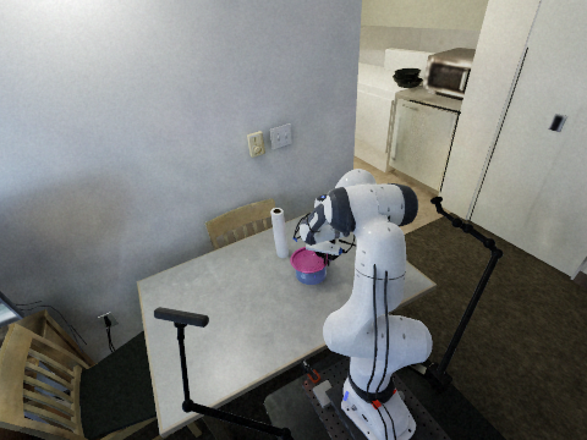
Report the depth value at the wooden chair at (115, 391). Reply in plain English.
Close to 4 feet.
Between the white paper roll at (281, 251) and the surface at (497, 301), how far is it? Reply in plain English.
About 5 feet apart.
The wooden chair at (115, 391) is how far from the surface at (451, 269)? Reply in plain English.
Close to 8 feet.
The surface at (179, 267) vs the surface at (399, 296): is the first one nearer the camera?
no
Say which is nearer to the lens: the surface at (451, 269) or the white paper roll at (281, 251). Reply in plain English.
The white paper roll at (281, 251) is in front.
